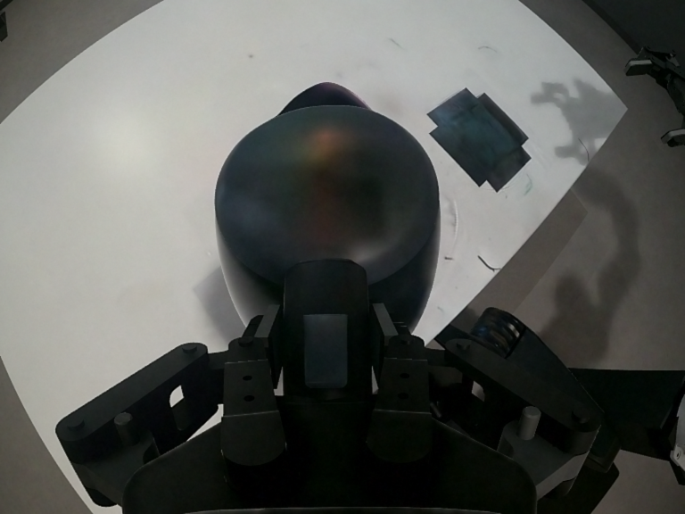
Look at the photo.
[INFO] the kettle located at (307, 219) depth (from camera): 15 centimeters
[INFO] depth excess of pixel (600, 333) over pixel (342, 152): 106 centimeters
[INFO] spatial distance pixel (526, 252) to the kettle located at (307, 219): 135 centimeters
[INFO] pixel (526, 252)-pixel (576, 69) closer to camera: Pixel (576, 69)
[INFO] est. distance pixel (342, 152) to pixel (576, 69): 73 centimeters
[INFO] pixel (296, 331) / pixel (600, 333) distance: 162 centimeters
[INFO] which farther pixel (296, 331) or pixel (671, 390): Pixel (671, 390)
